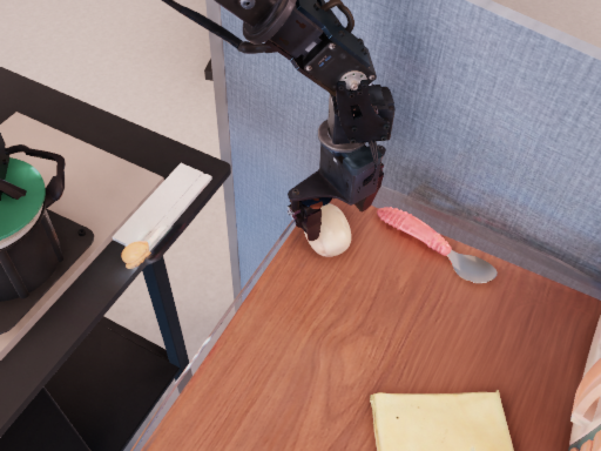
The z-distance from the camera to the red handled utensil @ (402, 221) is 592 mm.
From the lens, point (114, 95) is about 1799 mm away.
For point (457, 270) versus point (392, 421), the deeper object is point (457, 270).
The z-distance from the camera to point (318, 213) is 513 mm.
